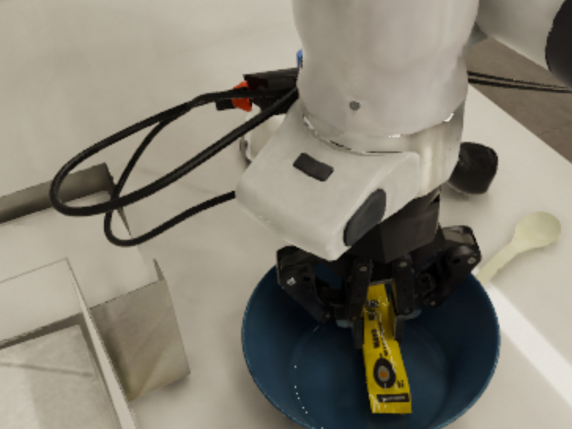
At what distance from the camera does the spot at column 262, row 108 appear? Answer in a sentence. In camera coordinates, the spot at column 262, row 108 has a depth of 448 millimetres.
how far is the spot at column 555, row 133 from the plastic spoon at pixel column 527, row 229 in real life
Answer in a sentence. The distance from the plastic spoon at pixel column 527, row 229 to the spot at column 555, row 133 is 1617 millimetres.
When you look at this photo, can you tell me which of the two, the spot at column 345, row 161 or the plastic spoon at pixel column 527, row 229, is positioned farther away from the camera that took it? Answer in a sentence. Given the spot at column 345, row 161 and the plastic spoon at pixel column 527, row 229, the farther one from the lens is the plastic spoon at pixel column 527, row 229.
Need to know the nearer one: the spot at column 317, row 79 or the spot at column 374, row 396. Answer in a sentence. Looking at the spot at column 317, row 79 and the spot at column 374, row 396, what sits nearer the lens is the spot at column 317, row 79.
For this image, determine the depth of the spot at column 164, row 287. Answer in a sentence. The spot at column 164, row 287 sits 471 millimetres from the camera.
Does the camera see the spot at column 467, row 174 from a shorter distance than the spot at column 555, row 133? yes
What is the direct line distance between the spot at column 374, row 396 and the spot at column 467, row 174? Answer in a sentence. The real-world distance between the spot at column 374, row 396 and the spot at column 467, row 174 is approximately 242 millimetres.
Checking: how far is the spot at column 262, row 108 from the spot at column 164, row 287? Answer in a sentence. Taking depth into account, the spot at column 262, row 108 and the spot at column 164, row 287 are 135 millimetres apart.
